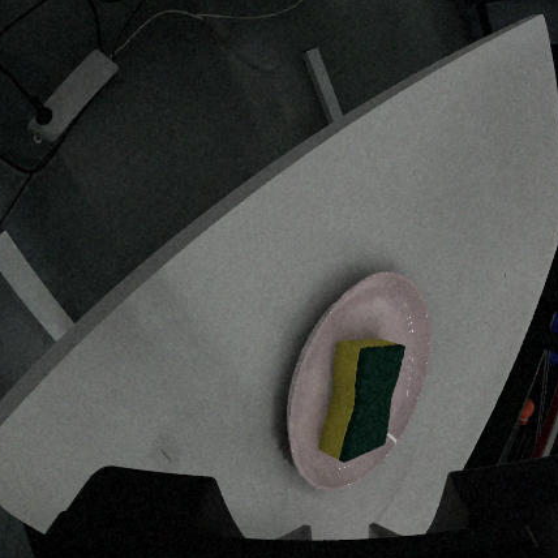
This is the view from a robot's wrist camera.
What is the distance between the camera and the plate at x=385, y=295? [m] 0.313 m from the camera.
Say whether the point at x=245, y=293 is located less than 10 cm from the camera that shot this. no
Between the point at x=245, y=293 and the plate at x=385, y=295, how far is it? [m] approx 0.138 m
